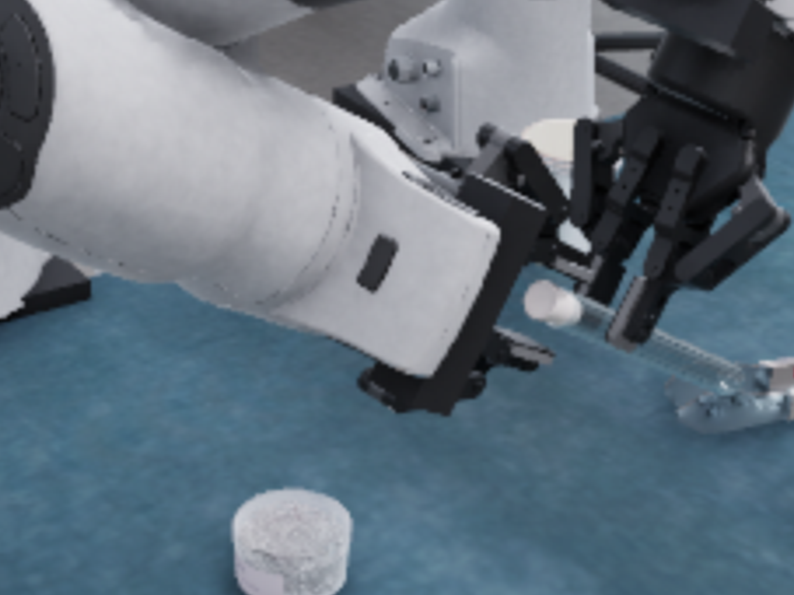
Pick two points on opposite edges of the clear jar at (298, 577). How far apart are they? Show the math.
Real size ≈ 5.6 cm
Edges: (238, 580), (345, 576)
Apparent size = √((345 - 238)² + (580 - 576)²) = 107 px
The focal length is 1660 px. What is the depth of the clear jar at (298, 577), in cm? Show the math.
Distance from the camera = focal length × real size / apparent size = 1660 × 5.6 / 107 = 86.9 cm
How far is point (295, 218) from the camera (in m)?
0.598
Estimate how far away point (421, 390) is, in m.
0.635
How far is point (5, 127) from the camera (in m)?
0.516
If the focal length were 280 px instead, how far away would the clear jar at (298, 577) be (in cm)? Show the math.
Distance from the camera = focal length × real size / apparent size = 280 × 5.6 / 107 = 14.7 cm
